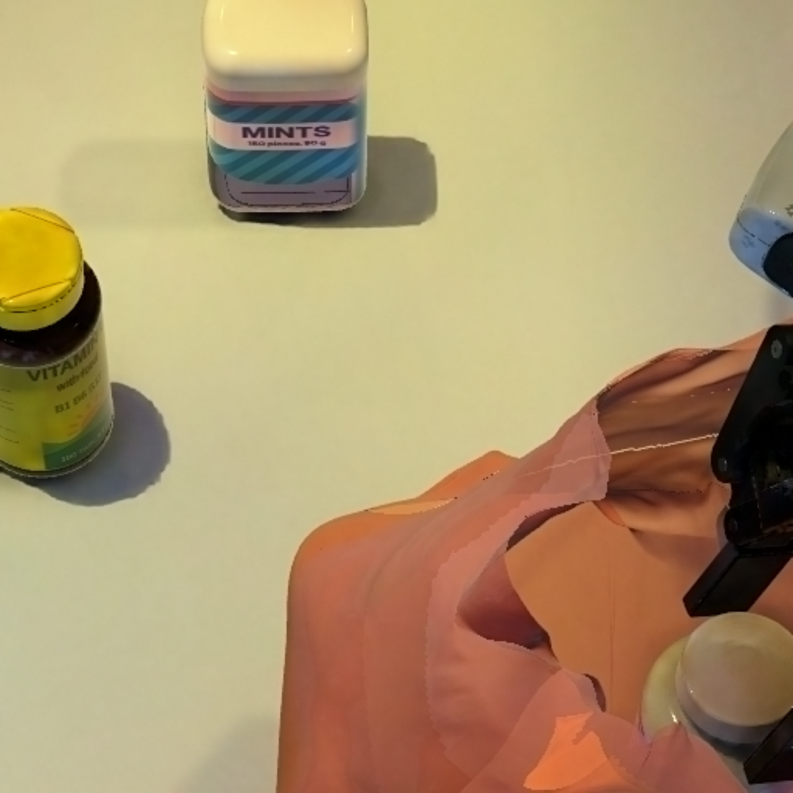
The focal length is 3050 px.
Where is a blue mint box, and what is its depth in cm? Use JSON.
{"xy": [282, 120], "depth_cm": 108.8}
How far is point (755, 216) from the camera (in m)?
0.785
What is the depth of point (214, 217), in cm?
114.2
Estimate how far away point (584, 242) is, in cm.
114.0
